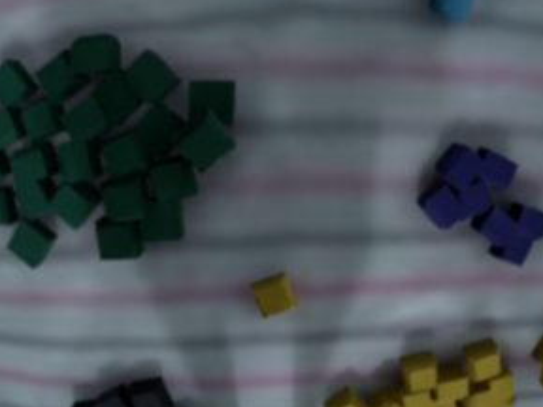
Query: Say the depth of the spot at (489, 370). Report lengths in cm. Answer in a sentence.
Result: As far as I can tell, the spot at (489, 370) is 12 centimetres from the camera.
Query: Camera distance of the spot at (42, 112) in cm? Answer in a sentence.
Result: The spot at (42, 112) appears at a camera distance of 11 centimetres.
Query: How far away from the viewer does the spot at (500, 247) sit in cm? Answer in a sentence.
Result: The spot at (500, 247) has a depth from the camera of 12 centimetres.
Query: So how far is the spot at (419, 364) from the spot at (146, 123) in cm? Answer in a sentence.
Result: In the real scene, the spot at (419, 364) and the spot at (146, 123) are separated by 10 centimetres, point to point.
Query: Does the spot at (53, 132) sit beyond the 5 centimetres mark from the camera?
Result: Yes
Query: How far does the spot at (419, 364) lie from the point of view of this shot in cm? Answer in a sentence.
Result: The camera sees the spot at (419, 364) at a depth of 13 centimetres.
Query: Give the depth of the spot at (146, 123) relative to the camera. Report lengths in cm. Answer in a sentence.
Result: From the viewpoint of this photo, the spot at (146, 123) is 11 centimetres away.
